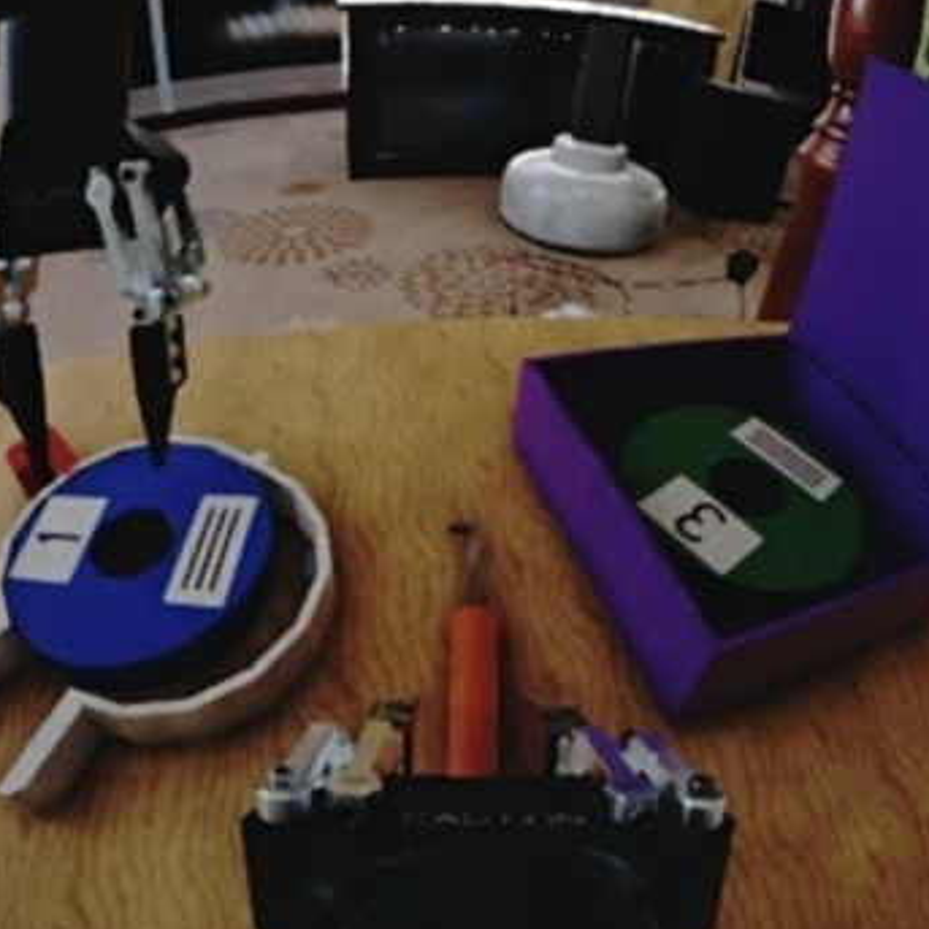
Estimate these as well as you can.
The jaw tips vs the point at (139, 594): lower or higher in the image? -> lower
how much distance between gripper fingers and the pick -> 2.3 centimeters
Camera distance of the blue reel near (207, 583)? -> 25.8 centimeters
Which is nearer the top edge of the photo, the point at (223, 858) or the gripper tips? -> the gripper tips
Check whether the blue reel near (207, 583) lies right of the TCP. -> no
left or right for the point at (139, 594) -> left
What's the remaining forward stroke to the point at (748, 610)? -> 4.5 centimeters
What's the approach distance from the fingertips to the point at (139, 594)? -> 2.7 centimeters
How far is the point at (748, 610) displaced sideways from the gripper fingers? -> right 12.2 centimeters
